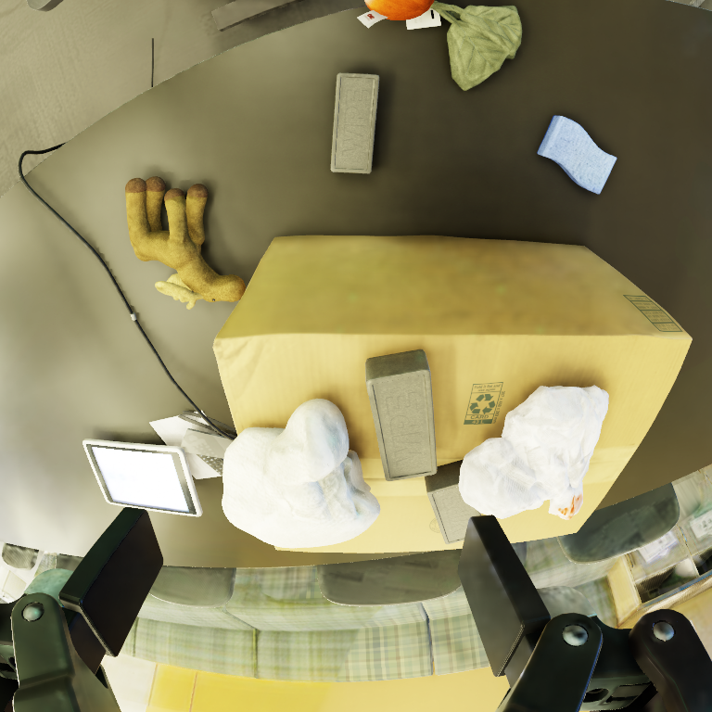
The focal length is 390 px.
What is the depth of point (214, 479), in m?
0.84
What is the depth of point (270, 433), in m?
0.34
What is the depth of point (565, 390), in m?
0.30
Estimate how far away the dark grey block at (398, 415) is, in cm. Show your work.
True size ≈ 4.9 cm
Endpoints: (373, 420), (433, 410)
Size in pixels = √((433 - 373)² + (420 - 410)²) = 61 px
Depth = focal length · true size / size in pixels = 390 · 4.9 / 61 = 31.3 cm
